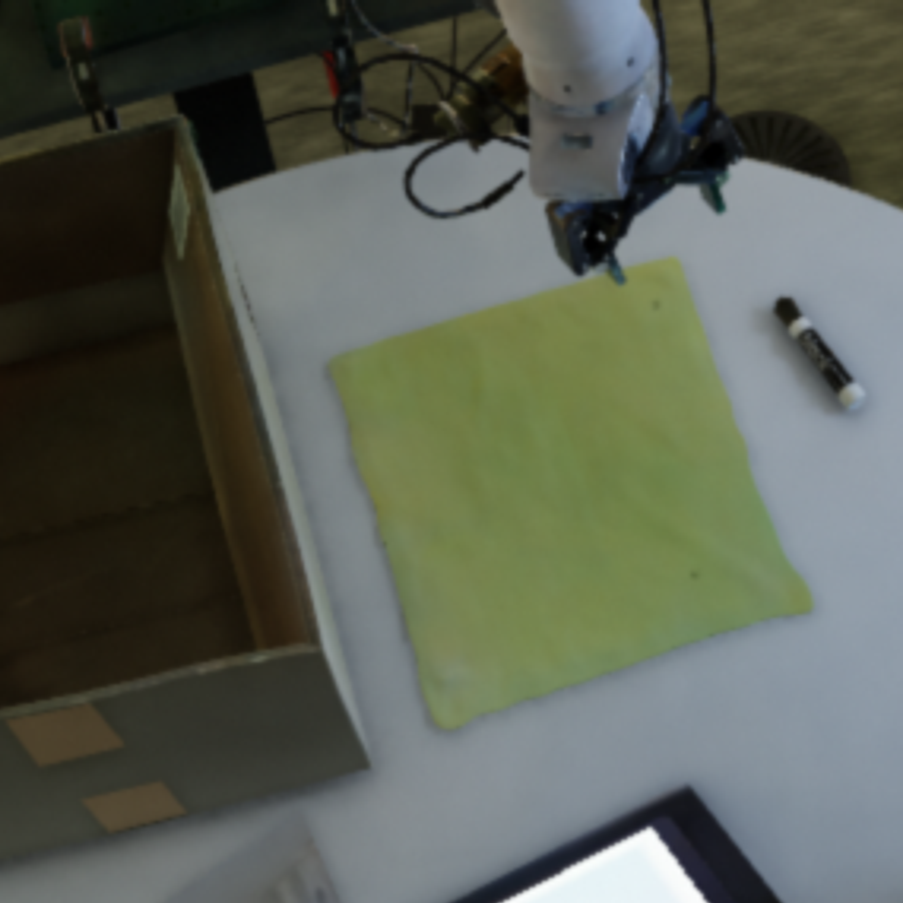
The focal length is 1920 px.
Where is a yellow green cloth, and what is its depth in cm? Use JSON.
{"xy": [486, 476], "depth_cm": 161.2}
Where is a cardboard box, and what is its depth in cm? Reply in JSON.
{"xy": [77, 540], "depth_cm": 159.7}
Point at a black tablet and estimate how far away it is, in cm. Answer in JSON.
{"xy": [638, 882], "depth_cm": 141.9}
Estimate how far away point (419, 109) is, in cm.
263.2
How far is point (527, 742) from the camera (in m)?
1.518
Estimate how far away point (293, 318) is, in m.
1.688
